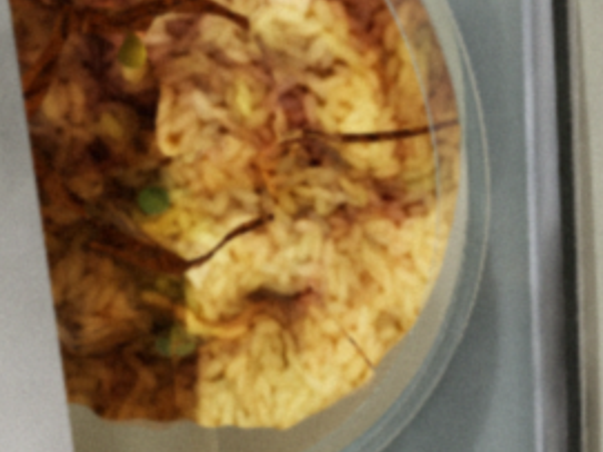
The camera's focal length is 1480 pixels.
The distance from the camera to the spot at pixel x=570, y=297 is 6.1 inches.
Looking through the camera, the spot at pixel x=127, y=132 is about 12.2 inches away.
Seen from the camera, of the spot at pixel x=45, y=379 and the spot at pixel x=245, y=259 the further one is the spot at pixel x=245, y=259.
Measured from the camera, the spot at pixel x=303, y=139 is 12.0 inches away.
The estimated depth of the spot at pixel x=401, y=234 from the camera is 12.1 inches.
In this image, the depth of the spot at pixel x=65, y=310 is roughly 12.7 inches.
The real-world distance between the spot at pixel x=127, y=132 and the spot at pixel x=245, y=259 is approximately 1.4 inches.
